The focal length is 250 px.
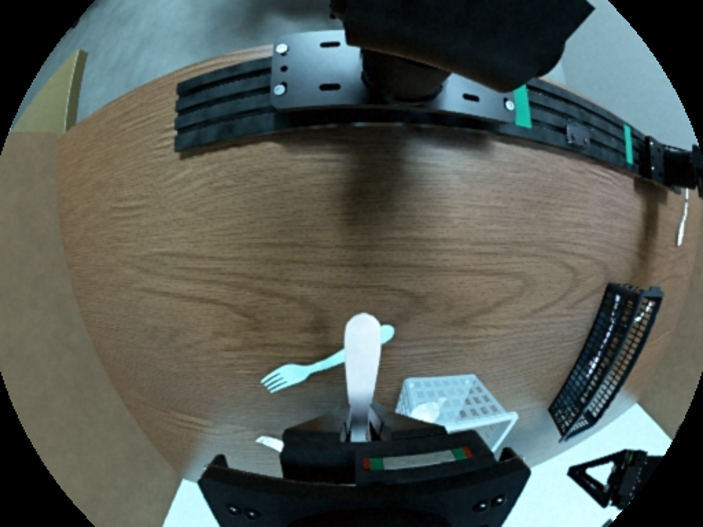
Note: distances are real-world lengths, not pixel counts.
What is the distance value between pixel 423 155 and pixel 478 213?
0.253 feet

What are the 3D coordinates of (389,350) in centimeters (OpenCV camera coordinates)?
(4.1, 9.5, 26.2)

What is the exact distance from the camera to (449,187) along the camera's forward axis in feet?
0.702

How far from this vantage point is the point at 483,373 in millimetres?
279

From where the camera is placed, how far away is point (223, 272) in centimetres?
23.4

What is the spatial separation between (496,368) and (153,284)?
1.462 ft

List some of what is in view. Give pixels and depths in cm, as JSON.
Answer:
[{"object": "plastic fork", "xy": [359, 336], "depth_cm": 12.3}, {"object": "dark plastic container", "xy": [625, 297], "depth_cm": 20.7}]

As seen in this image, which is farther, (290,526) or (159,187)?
(159,187)

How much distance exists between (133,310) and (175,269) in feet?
0.375

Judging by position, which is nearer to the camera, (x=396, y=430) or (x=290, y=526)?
(x=290, y=526)

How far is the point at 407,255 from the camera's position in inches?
9.13

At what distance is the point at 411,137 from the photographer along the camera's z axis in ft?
0.660

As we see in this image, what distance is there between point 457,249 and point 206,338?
294 millimetres

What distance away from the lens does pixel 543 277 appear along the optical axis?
0.794ft

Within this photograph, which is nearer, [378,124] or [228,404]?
[378,124]

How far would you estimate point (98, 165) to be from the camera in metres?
0.190

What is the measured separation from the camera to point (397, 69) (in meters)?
0.111

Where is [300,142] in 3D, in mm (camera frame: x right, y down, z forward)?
(-45, -106, 201)
